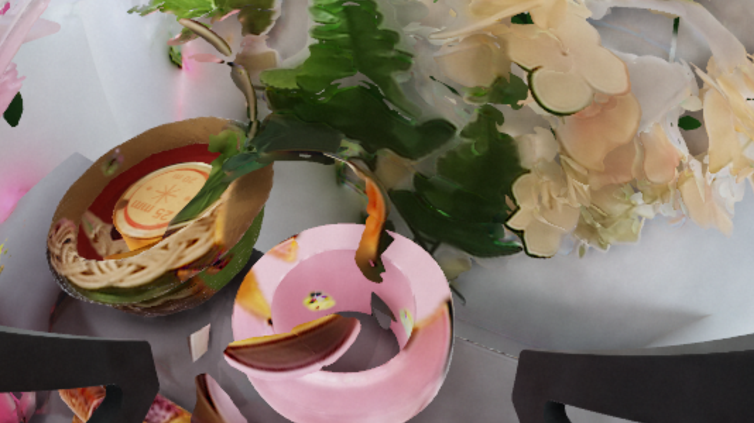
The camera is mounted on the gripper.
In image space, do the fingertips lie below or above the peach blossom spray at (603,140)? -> below
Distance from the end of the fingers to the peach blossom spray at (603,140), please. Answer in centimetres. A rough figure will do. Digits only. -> 12
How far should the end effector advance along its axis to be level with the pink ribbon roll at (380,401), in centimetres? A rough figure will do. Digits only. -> 1
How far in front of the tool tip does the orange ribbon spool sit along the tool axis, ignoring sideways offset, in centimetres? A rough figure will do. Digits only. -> 7
